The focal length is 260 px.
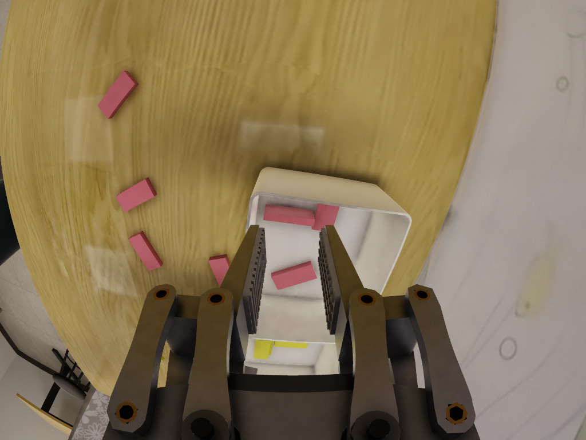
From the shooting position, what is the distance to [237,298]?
0.084 metres

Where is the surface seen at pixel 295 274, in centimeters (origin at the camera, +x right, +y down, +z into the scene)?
(0.2, 5.7, 26.6)

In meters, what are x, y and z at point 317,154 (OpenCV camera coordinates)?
(0.022, -0.059, 0.224)

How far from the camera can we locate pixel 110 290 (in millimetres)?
287

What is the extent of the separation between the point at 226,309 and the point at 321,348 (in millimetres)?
312

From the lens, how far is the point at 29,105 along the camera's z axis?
0.170m

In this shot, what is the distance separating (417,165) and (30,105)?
454mm

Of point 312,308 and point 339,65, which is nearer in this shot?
point 339,65

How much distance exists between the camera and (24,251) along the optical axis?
257 mm

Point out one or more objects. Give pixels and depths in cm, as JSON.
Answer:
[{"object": "pink block", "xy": [106, 105], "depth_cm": 18.3}]

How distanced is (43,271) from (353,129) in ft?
1.622

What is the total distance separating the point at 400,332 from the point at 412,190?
198 millimetres

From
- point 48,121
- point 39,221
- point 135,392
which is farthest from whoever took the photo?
point 39,221

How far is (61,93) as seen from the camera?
17.4 cm

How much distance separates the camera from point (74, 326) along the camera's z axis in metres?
0.328

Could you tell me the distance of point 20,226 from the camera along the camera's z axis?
0.237 m

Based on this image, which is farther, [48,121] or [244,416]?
[48,121]

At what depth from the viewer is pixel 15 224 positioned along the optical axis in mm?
235
